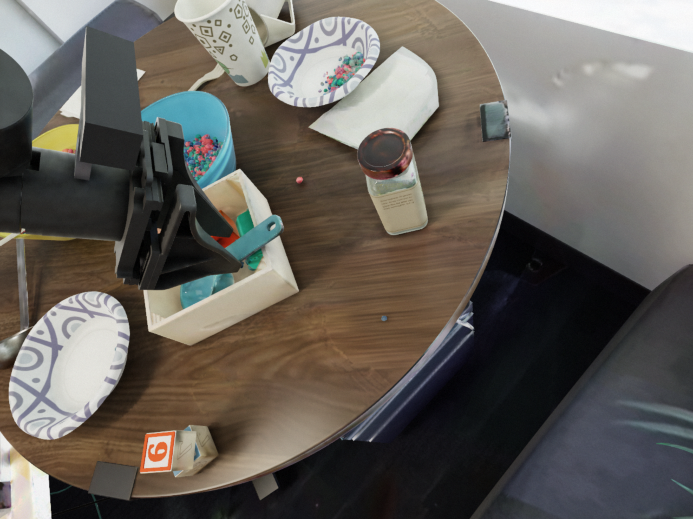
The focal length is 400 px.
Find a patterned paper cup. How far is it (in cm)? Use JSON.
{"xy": [224, 28], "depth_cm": 48.8}
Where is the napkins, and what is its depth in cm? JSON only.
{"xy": [412, 96], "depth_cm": 45.1}
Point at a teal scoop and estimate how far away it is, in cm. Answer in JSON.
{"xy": [259, 240], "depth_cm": 36.4}
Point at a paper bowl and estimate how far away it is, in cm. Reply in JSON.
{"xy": [84, 334], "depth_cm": 46.7}
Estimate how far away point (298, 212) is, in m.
0.451
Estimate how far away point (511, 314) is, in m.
1.341
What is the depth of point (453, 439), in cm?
123.5
